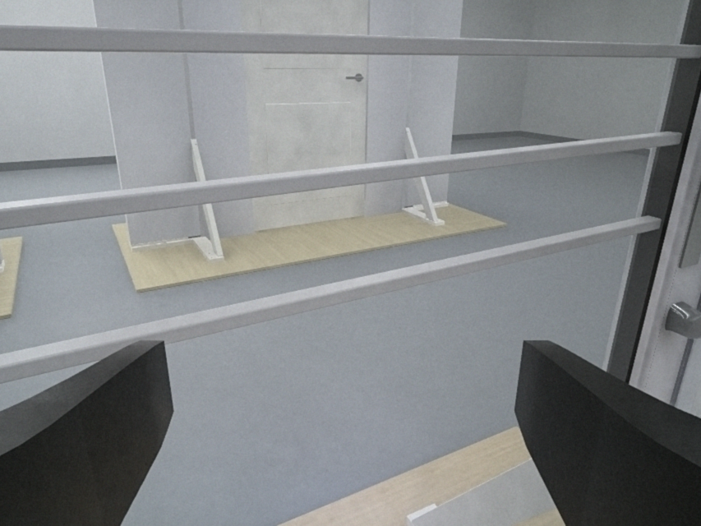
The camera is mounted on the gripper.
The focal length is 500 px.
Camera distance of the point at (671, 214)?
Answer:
42.1 cm.
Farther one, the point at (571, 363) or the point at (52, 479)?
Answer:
The point at (571, 363).
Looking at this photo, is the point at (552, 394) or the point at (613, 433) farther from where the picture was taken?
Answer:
The point at (552, 394).
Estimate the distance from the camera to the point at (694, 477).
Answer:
6.4 cm.
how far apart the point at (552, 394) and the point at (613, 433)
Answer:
2.2 cm.
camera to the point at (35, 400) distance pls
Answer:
8.7 cm.
